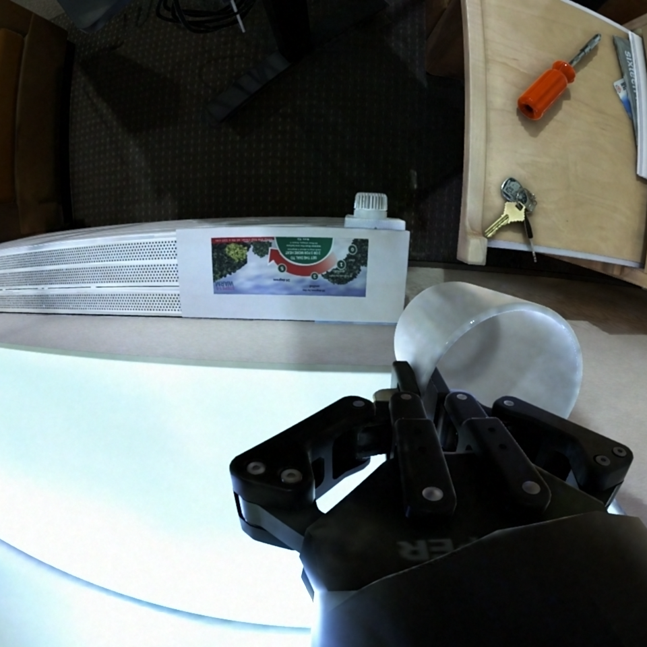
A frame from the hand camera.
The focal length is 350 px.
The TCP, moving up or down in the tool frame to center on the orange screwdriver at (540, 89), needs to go 23cm up.
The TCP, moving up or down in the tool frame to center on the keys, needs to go 10cm up.
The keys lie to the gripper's right.
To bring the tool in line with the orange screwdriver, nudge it right.
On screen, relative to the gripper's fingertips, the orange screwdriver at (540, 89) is higher.
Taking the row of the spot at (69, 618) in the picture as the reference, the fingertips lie above it.
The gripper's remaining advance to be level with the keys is 19cm.
